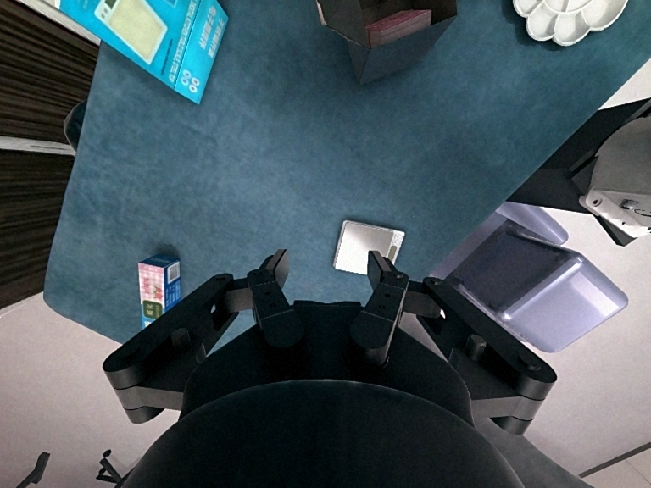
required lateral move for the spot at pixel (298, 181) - Left
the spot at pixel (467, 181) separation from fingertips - 360 mm
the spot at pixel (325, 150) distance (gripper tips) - 268 mm
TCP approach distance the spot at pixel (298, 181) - 247 mm
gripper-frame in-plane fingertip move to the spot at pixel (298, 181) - Left by 57 mm, up by 51 mm
